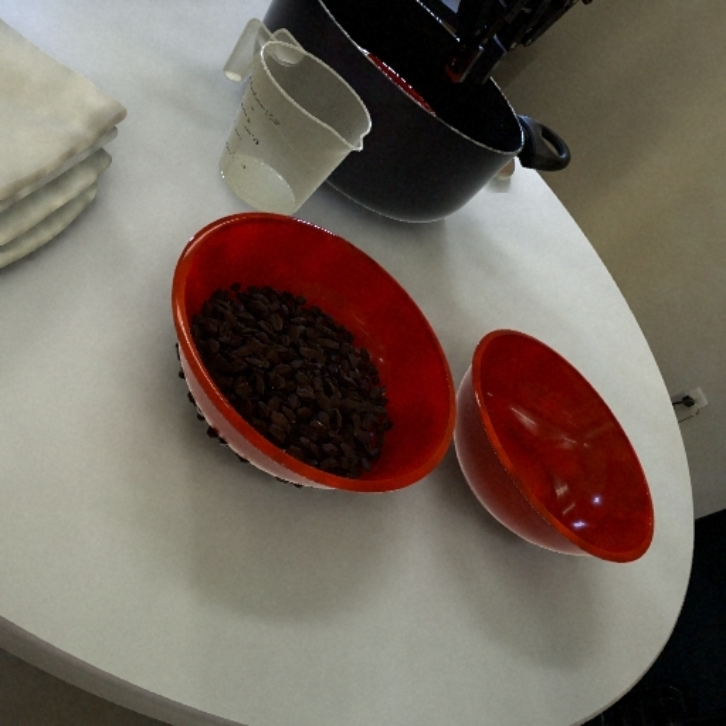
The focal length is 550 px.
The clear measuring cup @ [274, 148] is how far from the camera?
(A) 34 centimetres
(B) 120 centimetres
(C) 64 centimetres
A
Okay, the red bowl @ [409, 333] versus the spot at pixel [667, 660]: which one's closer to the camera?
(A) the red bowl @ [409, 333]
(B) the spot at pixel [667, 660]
A
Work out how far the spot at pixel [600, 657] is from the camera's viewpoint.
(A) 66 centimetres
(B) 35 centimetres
B
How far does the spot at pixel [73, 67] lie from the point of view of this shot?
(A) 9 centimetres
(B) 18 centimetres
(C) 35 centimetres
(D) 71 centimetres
C
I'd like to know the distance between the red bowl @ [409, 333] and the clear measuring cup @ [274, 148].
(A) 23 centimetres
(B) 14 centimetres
B
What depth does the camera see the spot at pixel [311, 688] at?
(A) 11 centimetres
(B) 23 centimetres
B
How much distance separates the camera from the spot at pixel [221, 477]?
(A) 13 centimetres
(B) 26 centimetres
B
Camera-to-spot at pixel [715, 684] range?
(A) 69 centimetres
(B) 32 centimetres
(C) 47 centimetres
A
